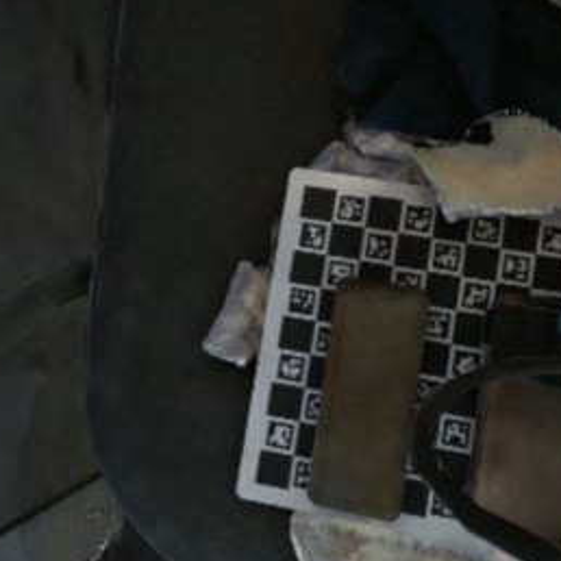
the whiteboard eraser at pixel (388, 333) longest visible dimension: 125 mm
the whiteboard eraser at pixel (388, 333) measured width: 50 mm
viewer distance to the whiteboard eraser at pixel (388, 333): 330 mm
